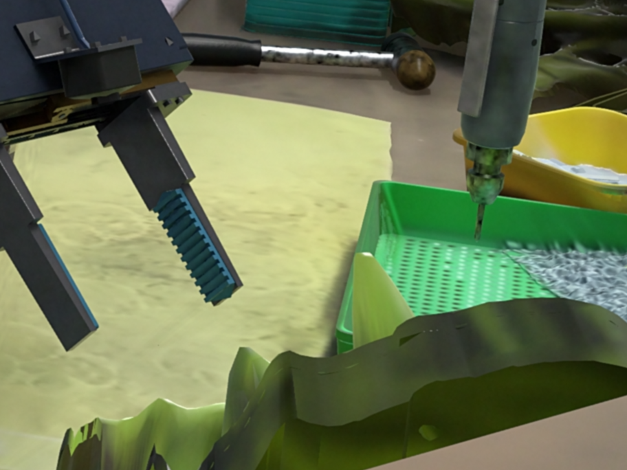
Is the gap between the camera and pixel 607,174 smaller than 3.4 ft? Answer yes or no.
No

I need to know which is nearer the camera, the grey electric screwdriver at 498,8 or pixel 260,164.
The grey electric screwdriver at 498,8

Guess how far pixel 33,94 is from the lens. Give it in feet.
4.5 ft

